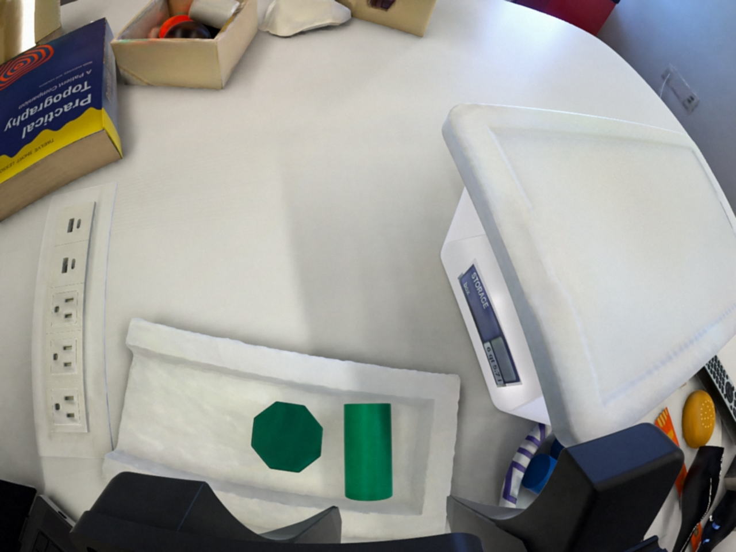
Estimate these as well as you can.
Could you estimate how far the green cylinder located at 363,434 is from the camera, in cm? 19.5 centimeters.
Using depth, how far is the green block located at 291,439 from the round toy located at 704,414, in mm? 444 millimeters.
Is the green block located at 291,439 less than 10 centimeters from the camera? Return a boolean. False
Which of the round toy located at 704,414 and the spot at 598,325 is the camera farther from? The round toy located at 704,414.
